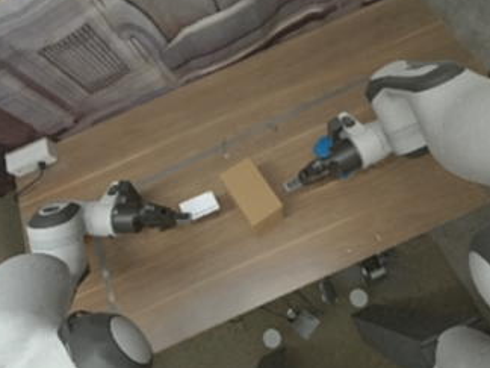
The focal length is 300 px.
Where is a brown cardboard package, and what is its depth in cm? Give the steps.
Pixel: (247, 194)
Edge pixels: (236, 207), (269, 185)
Apparent size = √((269 − 236)² + (207 − 185)²) = 40 px
Actual size ≈ 9.2 cm
Depth = focal length × actual size ÷ apparent size = 300 × 9.2 ÷ 40 = 69.0 cm
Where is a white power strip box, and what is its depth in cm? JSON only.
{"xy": [44, 150], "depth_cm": 94.5}
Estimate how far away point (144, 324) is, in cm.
79.5
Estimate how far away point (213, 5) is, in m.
0.79
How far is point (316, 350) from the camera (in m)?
1.50
